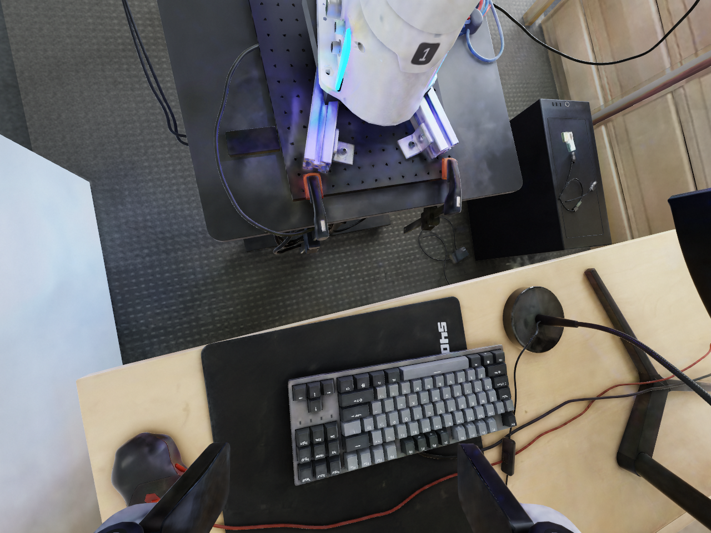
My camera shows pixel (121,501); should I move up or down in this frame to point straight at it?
The answer is down.

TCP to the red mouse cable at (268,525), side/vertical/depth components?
Head 113 mm left, 257 mm down and 271 mm forward.

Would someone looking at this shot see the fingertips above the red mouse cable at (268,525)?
Yes.

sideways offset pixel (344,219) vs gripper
I'd say 14 mm left.

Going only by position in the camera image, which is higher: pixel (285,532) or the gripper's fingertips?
The gripper's fingertips are higher in the camera image.

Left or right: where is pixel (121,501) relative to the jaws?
Left, I think.

